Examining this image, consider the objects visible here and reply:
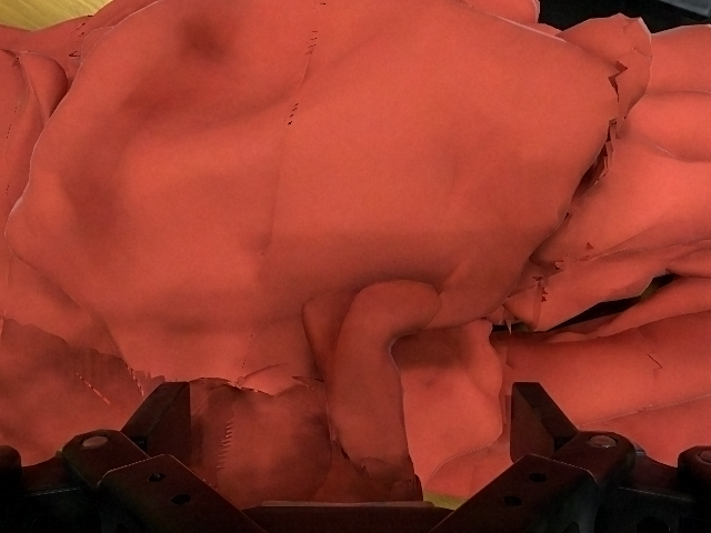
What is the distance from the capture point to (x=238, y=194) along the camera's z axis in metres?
0.19

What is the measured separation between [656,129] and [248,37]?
146 mm

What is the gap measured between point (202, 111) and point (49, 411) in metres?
0.11

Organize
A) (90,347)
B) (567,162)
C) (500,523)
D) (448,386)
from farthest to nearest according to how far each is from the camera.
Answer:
(448,386)
(90,347)
(567,162)
(500,523)

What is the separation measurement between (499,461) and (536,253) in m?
0.12

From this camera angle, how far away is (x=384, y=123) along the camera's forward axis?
7.48 inches

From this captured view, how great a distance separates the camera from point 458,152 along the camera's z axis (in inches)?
7.52

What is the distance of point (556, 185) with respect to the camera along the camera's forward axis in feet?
0.60

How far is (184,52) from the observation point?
19.2cm

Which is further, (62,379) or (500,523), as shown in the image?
(62,379)

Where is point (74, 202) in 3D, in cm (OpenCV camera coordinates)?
(-7.5, -1.7, 17.2)

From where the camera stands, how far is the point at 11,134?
20.7 cm

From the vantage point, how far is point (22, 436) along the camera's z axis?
0.21 meters

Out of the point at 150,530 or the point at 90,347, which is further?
the point at 90,347

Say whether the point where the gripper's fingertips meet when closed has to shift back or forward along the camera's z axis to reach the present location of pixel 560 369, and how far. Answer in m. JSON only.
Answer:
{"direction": "forward", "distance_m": 0.060}

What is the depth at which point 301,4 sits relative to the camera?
0.690 feet

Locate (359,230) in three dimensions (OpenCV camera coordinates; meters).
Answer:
(0.001, -0.011, 0.198)

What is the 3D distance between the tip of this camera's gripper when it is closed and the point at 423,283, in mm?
42

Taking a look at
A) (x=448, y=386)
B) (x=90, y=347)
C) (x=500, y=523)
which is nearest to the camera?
(x=500, y=523)

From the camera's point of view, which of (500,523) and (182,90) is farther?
(182,90)

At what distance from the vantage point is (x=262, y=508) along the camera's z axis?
105 millimetres

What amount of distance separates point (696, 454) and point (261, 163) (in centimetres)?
13.2

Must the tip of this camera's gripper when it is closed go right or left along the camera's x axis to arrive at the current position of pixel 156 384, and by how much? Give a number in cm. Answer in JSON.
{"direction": "left", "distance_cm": 5.7}

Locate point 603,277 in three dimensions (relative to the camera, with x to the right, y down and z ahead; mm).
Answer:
(96, 4, 250)

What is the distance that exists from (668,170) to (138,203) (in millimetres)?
171

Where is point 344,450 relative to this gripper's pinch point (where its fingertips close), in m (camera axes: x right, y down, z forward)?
(-0.002, 0.010, -0.019)

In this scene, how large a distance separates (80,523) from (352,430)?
0.07m
